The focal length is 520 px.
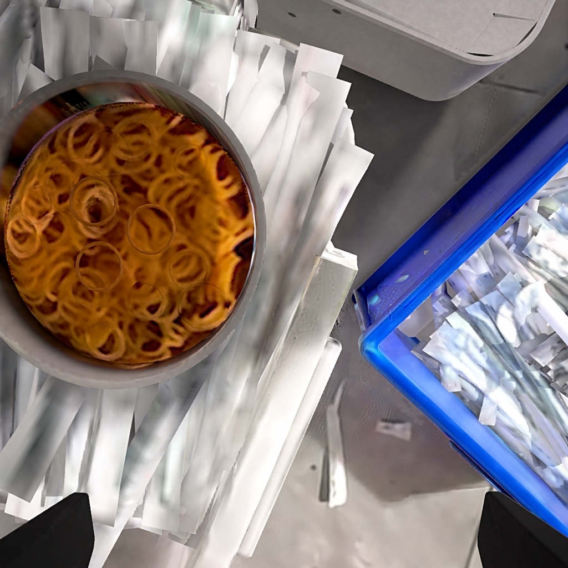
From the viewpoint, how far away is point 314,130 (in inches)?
10.40

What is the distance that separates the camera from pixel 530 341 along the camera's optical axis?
582 millimetres

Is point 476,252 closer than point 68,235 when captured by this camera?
No

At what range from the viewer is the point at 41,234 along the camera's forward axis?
22.7 centimetres

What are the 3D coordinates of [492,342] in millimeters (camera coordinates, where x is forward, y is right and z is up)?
(600, 242, -68)

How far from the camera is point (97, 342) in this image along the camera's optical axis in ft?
0.759

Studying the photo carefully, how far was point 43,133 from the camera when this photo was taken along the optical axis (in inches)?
9.13

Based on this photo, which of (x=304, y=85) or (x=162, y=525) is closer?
(x=304, y=85)

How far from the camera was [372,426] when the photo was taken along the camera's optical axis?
76.0 cm

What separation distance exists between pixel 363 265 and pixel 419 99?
0.754 feet

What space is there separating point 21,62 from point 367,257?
526 millimetres

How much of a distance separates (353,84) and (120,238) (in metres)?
0.538

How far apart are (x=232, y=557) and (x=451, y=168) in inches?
21.58

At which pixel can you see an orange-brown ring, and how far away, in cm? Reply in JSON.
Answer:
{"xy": [115, 193], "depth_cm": 21.7}

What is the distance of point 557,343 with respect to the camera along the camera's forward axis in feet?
1.818

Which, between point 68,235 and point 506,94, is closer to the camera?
point 68,235

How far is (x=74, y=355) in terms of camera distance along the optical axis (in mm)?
232

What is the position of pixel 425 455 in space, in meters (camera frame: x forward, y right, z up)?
(0.762, 0.210, -0.253)
